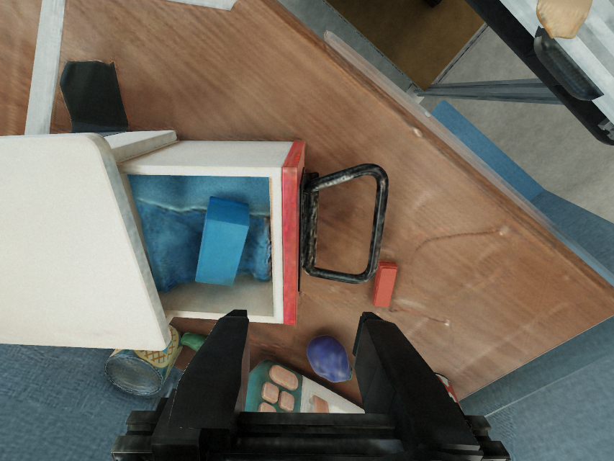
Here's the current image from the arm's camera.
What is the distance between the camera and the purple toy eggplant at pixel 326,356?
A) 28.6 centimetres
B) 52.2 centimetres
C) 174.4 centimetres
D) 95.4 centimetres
A
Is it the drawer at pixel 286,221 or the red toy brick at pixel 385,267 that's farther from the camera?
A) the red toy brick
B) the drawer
A
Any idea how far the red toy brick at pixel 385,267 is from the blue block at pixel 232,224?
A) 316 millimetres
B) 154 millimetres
B
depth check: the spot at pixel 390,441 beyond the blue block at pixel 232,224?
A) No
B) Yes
A
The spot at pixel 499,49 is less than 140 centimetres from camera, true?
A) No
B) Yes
B
